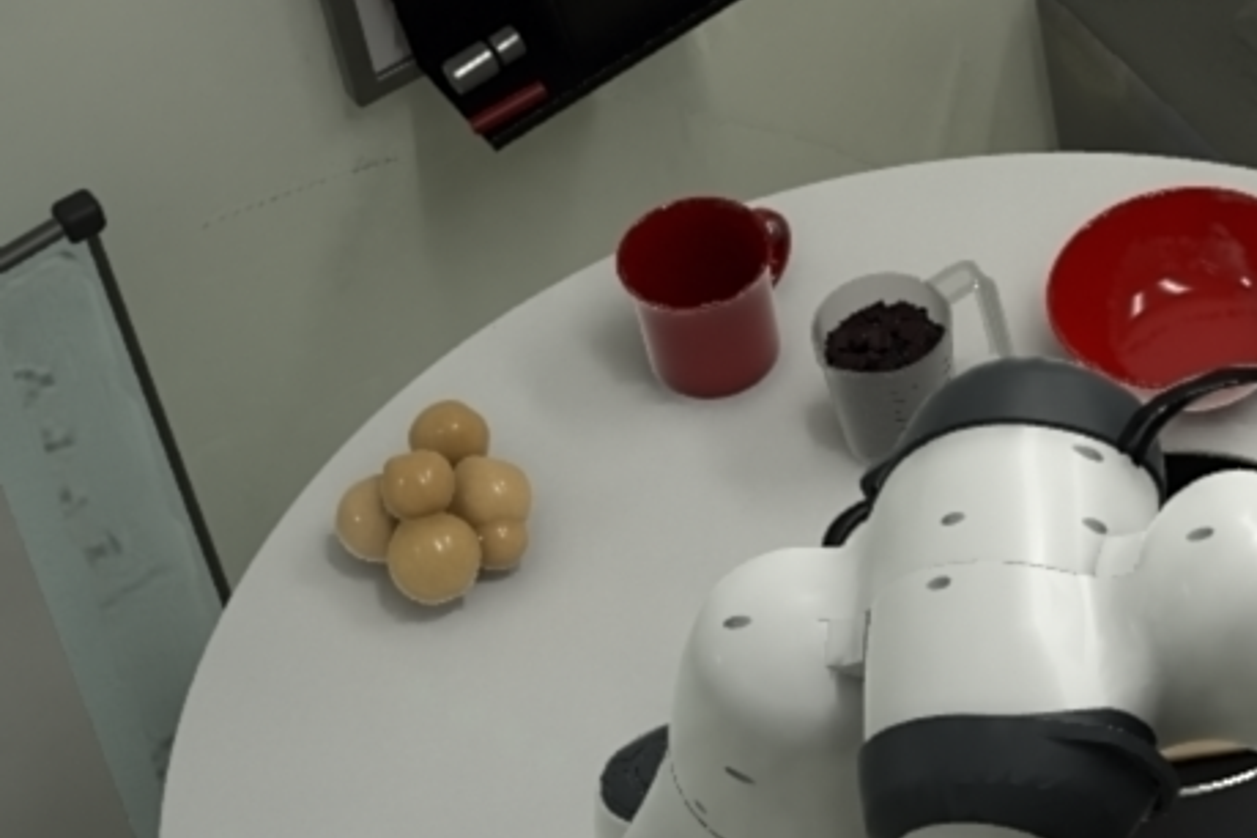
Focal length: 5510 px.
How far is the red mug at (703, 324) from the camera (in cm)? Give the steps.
Physical size ≈ 11.7 cm
Edge pixels: (703, 197), (703, 399)
Apparent size = 399 − 197 = 202 px
Distance from the camera = focal length × physical size ÷ apparent size = 5510 × 11.7 ÷ 202 = 319.1 cm
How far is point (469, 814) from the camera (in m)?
3.025
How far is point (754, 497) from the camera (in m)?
3.155
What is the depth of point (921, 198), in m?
3.298
